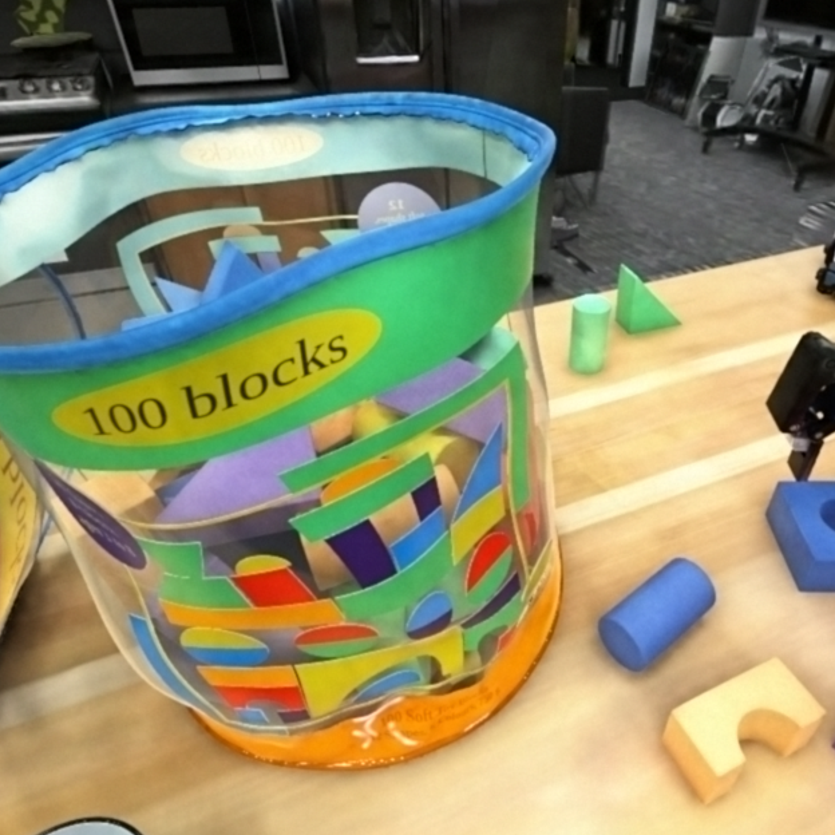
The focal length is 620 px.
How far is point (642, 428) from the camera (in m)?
0.580
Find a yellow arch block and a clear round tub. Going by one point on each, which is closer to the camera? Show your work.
Yellow arch block: pixel (697, 746), depth ≈ 32.2 cm
Clear round tub: pixel (404, 444), depth ≈ 22.2 cm
Depths: 22.2 < 32.2
Closer: clear round tub
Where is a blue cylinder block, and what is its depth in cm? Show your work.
Position in the image: (640, 612)
Edge pixels: (610, 653), (706, 573)
Size in pixels = √((706 - 610)² + (653 - 573)²) = 125 px
True size ≈ 8.2 cm
Distance from the camera = focal length × true size / size in pixels = 620 × 8.2 / 125 = 40.7 cm
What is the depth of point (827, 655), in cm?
40.2
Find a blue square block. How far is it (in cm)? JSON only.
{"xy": [826, 535], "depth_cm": 43.2}
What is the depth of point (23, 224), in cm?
32.1
